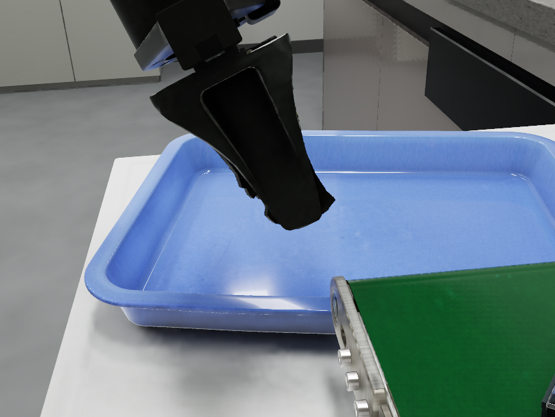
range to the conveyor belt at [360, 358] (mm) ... 229
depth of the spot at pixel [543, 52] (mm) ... 718
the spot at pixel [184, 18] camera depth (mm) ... 175
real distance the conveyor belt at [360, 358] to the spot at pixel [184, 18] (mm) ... 136
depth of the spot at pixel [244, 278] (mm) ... 393
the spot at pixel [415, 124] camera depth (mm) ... 1189
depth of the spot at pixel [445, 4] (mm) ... 996
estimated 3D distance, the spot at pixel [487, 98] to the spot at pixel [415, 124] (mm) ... 322
